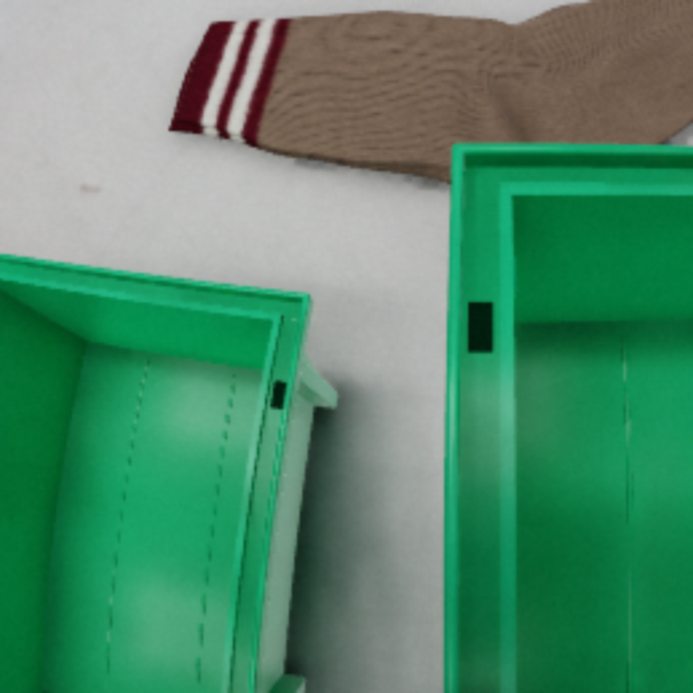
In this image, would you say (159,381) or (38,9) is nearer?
(159,381)

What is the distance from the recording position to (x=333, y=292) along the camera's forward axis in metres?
0.24

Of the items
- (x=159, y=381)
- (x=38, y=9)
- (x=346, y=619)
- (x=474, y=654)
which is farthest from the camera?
(x=38, y=9)

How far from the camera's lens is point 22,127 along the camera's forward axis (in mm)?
289

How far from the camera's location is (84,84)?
0.29 m

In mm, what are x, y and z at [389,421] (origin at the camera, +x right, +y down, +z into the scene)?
(15, 27, 230)

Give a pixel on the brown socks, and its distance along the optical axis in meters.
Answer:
[410, 113], 0.244 meters

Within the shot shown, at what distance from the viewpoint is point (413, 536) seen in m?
0.22

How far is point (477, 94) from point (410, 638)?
0.21 meters

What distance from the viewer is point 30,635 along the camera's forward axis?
21.6 cm

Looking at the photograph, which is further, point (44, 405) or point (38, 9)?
point (38, 9)

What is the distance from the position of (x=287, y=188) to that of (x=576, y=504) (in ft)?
0.58

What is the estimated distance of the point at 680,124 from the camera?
229 mm

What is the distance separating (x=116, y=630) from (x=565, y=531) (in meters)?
0.18

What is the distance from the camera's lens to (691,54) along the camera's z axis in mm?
236

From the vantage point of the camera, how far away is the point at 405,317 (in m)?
0.24

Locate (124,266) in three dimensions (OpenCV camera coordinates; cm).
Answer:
(-9.6, -3.1, 26.0)

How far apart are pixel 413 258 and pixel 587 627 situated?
0.15m
